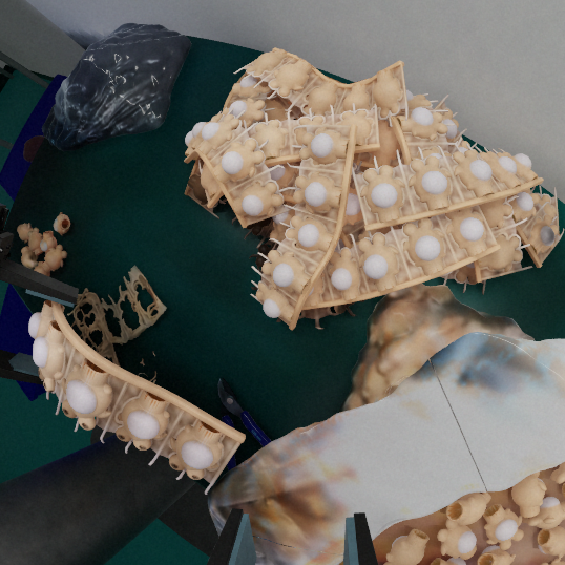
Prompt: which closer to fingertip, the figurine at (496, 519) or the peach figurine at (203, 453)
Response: My pick is the peach figurine.

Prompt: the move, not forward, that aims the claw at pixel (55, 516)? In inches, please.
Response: Correction is 11.2 in to the left and 6.1 in down.

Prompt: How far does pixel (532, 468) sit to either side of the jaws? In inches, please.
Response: Probably 6.2 in to the right.

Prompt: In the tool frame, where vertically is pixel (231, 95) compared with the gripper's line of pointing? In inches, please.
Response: Looks like 11.2 in up.

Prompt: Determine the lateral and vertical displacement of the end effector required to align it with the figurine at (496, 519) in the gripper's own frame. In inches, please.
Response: The sideways and vertical offset from the gripper's axis to the figurine at (496, 519) is 5.9 in to the right and 3.8 in down.

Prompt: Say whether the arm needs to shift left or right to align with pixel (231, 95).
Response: Left, no doubt.

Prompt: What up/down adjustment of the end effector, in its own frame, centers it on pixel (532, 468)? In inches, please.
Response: The up/down move of the end effector in its own frame that lines it up with pixel (532, 468) is 1.4 in down.

